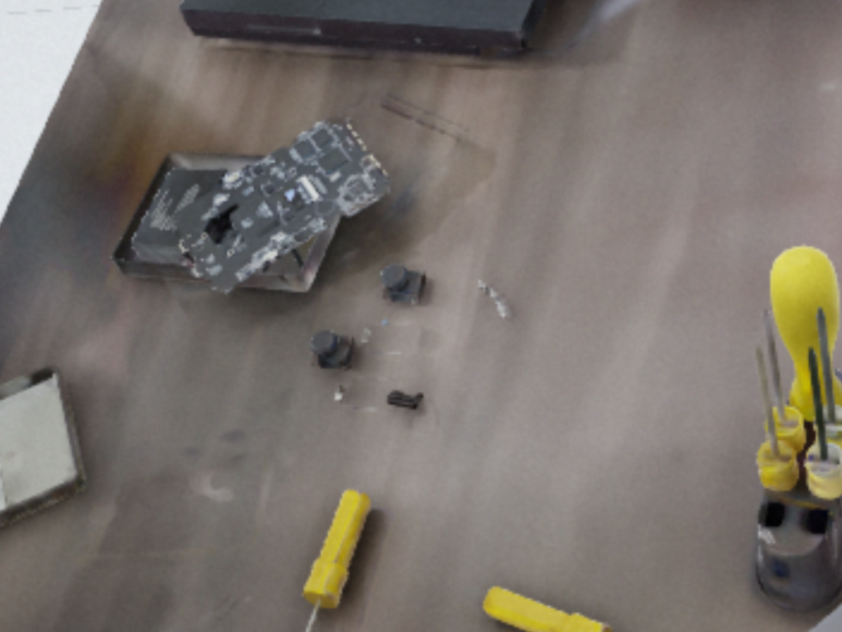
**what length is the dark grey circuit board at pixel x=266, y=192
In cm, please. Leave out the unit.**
11.4

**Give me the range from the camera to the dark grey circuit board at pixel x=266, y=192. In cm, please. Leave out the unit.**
83.7

